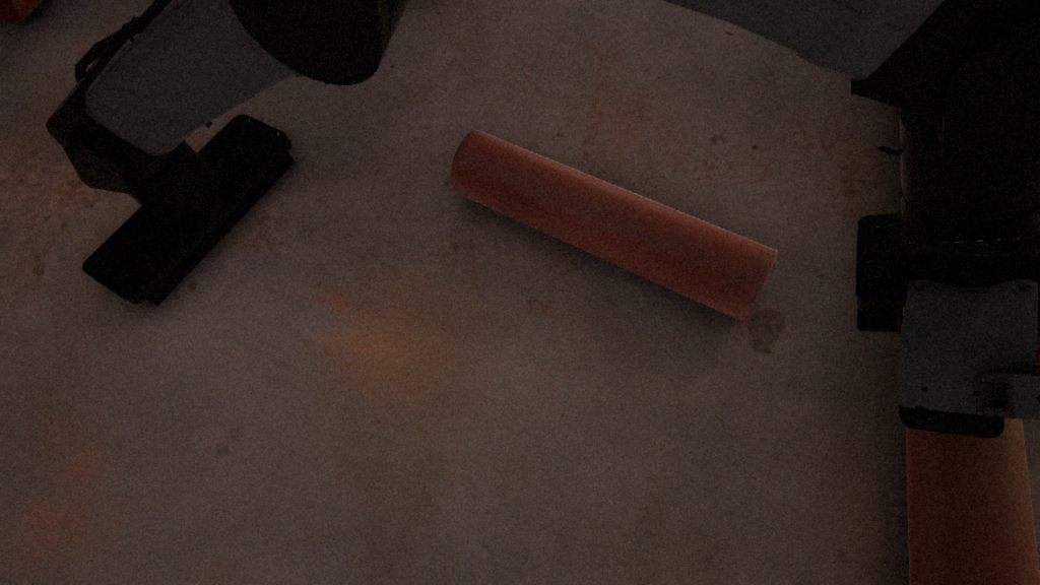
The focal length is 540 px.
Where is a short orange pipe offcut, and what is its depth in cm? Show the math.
Location: (689, 257)
Opposite edges: (453, 161), (762, 287)
Size in the image = √((762 - 453)² + (287 - 161)²) = 334 px
Real size ≈ 25.7 cm
Distance = focal length · real size / size in the image = 540 · 25.7 / 334 = 41.6 cm
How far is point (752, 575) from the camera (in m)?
0.343
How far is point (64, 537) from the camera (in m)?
0.390
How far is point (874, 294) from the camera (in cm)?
31.0
